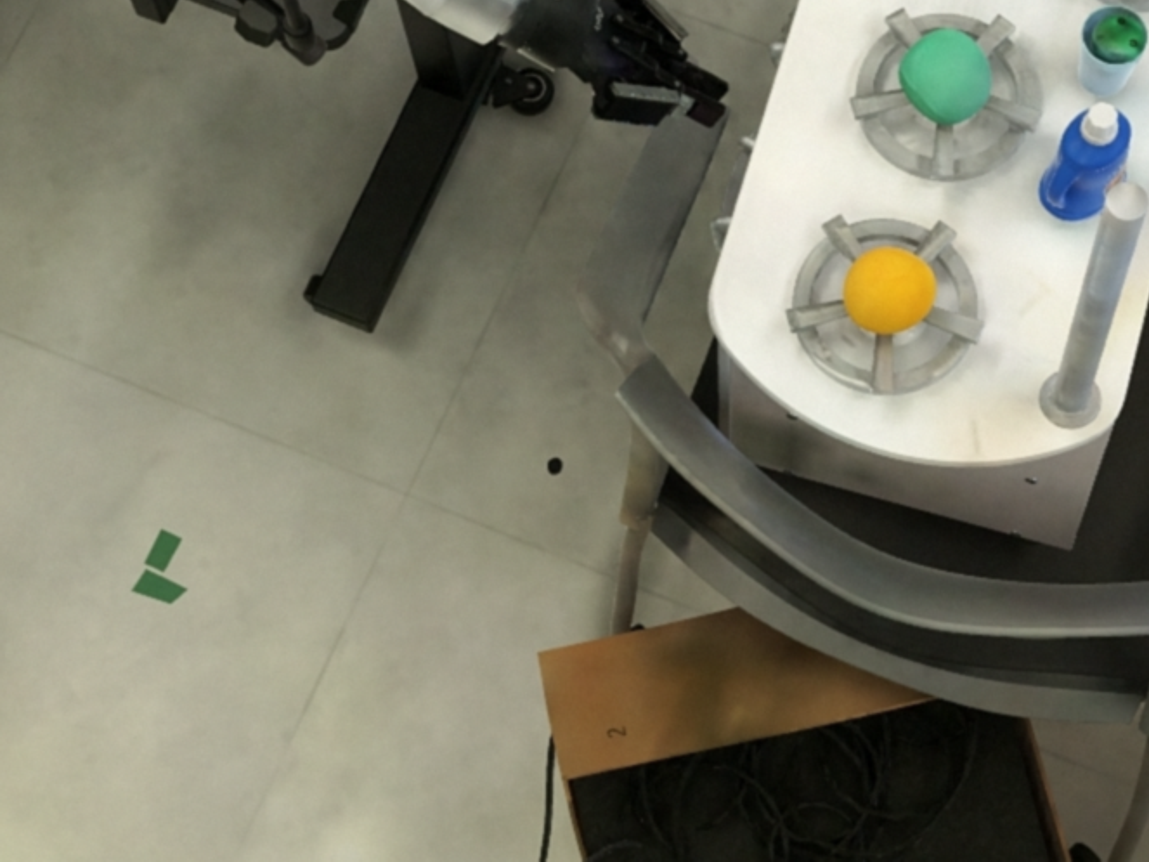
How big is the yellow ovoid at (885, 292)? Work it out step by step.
Real size ≈ 6.4 cm
Edge pixels: (856, 323), (920, 258)
Size in pixels = √((920 - 856)² + (323 - 258)²) = 91 px
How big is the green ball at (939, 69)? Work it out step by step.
Real size ≈ 6.7 cm
Edge pixels: (914, 43), (979, 109)
Size in pixels = √((979 - 914)² + (109 - 43)²) = 93 px
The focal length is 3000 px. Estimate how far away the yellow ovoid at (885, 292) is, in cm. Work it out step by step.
Depth = focal length × real size / size in pixels = 3000 × 6.4 / 91 = 211.0 cm
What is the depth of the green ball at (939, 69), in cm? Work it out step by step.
Depth = focal length × real size / size in pixels = 3000 × 6.7 / 93 = 216.1 cm
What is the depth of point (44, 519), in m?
3.018
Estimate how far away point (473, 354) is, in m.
3.078
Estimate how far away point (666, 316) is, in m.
3.089
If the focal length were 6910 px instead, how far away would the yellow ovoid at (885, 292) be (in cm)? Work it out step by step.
Depth = focal length × real size / size in pixels = 6910 × 6.4 / 91 = 486.0 cm
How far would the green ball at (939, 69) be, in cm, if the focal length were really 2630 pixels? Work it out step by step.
Depth = focal length × real size / size in pixels = 2630 × 6.7 / 93 = 189.5 cm
